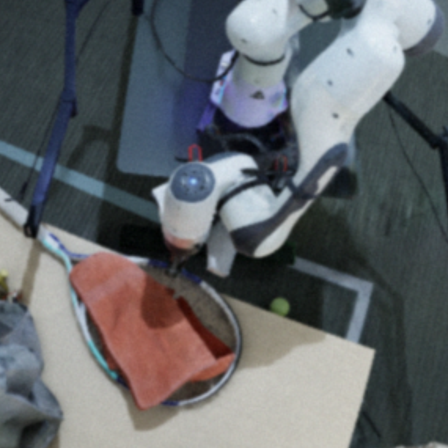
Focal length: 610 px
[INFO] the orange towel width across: 197 millimetres.
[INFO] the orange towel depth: 1146 millimetres.
